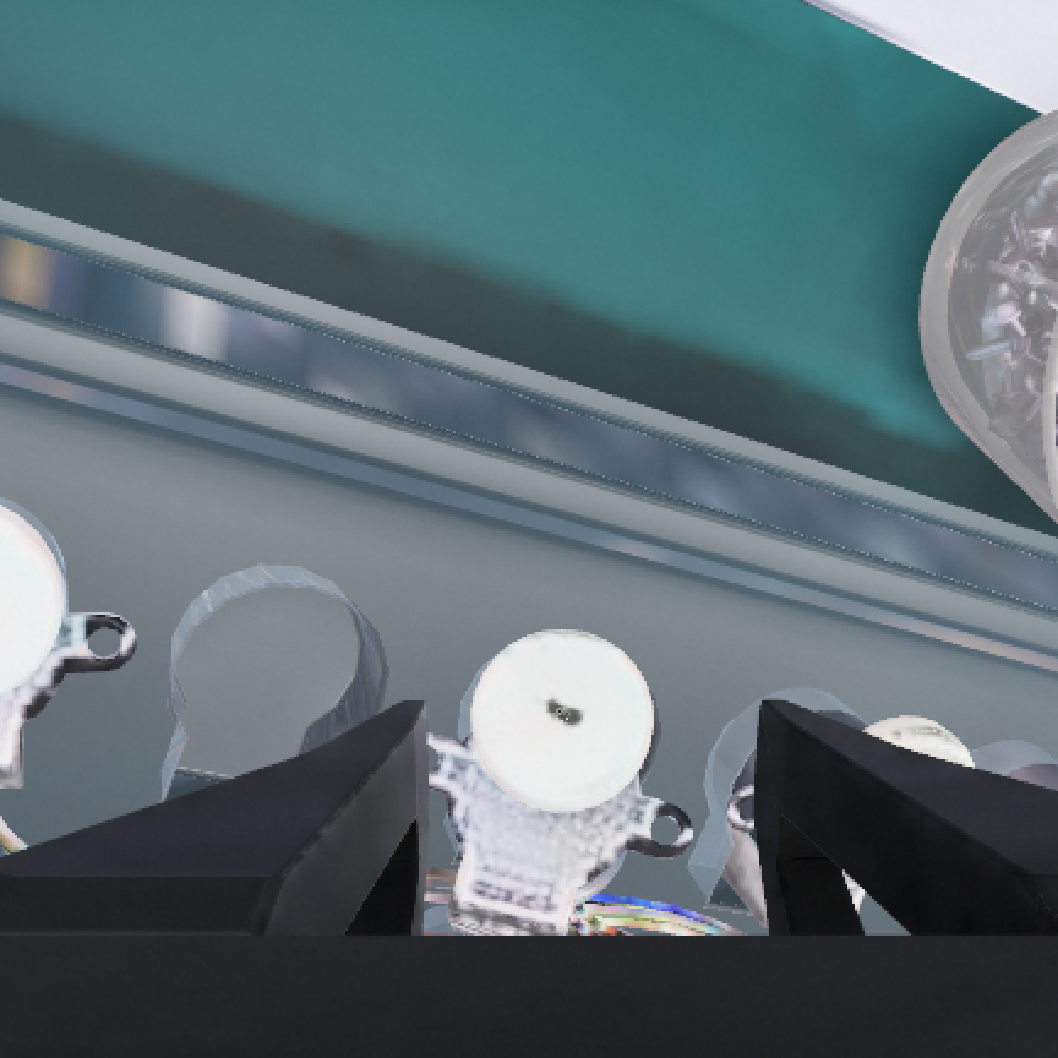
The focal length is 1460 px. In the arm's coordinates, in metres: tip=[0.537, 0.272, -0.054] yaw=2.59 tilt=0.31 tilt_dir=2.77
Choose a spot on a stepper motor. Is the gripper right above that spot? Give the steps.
Stepper motor: at (569, 787)
Going straight down, the gripper lands at: (536, 679)
Offset right in the image ~ 0.000 m
Offset up in the image ~ -0.010 m
Image right, in the arm's axes = (cos(yaw), sin(yaw)) = (cos(2.59), sin(2.59)) = (-0.852, 0.524)
Image up, in the arm's axes = (-sin(yaw), cos(yaw)) = (-0.524, -0.852)
Move = offset right * image right + offset up * image up = 0.000 * (-0.852, 0.524) + (-0.010) * (-0.524, -0.852) = (0.005, 0.009) m
Target = tip + move = (0.537, 0.272) + (0.005, 0.009) = (0.542, 0.281) m
Distance to move = sqrt(0.005**2 + 0.009**2) = 0.010 m
Lined up (within 0.02 m)? 0.010 < 0.02, so yes
